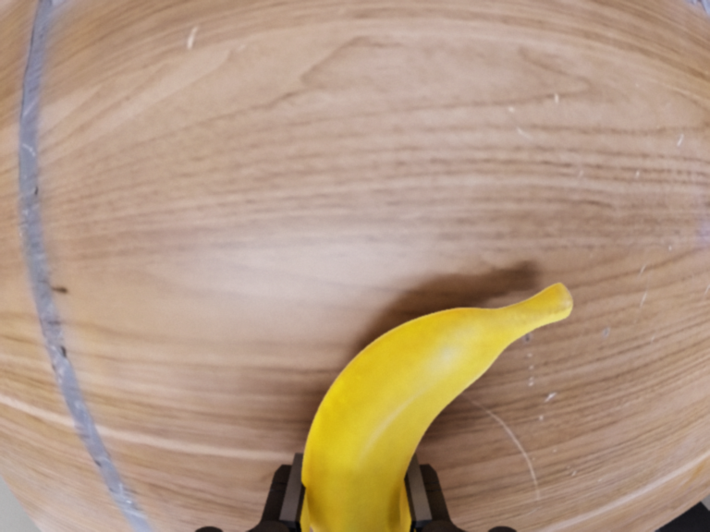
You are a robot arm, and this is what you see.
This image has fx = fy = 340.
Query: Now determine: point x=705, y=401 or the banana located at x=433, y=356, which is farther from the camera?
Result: Point x=705, y=401.
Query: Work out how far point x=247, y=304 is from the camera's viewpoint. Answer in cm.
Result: ~12.3 cm.
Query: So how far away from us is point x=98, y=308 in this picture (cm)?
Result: ~12.4 cm.
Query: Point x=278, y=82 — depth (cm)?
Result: ~10.6 cm.
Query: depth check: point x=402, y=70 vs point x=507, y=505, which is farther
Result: Point x=507, y=505.
